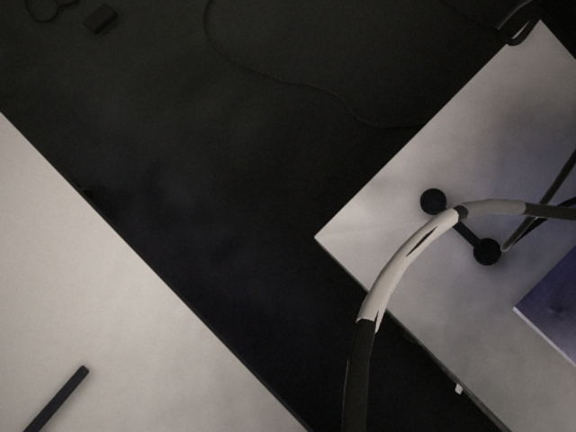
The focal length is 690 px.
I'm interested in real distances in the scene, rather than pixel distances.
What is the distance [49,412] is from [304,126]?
0.966m

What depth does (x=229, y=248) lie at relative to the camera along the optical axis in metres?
1.488

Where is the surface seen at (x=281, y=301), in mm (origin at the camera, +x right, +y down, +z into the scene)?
(-14, 179, 1434)

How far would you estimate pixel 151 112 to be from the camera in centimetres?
161.7

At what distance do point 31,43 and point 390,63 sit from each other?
90.8 centimetres

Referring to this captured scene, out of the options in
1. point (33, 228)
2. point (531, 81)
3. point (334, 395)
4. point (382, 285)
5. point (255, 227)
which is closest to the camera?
point (382, 285)

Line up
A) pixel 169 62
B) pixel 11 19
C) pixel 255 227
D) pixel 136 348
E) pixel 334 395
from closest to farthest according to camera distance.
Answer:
pixel 136 348
pixel 334 395
pixel 255 227
pixel 169 62
pixel 11 19

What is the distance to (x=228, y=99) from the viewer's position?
158.4 centimetres

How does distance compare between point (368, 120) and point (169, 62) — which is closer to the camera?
point (368, 120)

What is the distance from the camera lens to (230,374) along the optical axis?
669 millimetres

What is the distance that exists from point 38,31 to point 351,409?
1799mm

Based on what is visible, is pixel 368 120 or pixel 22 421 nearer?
pixel 22 421

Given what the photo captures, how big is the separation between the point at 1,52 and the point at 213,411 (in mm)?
1411

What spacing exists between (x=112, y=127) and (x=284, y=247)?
0.522 meters

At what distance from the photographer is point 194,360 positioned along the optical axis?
68.0 cm

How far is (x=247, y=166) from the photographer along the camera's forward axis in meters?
1.530

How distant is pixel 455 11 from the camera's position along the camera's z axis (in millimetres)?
1516

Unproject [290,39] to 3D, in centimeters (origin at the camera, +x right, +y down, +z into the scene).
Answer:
(0.5, -40.8, 159.1)

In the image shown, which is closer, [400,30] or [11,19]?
[400,30]

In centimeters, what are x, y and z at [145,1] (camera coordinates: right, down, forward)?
(-35.3, -53.1, 170.3)

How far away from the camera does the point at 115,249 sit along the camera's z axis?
28.70 inches

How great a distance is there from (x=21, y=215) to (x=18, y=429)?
0.748 ft

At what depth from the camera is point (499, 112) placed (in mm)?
653
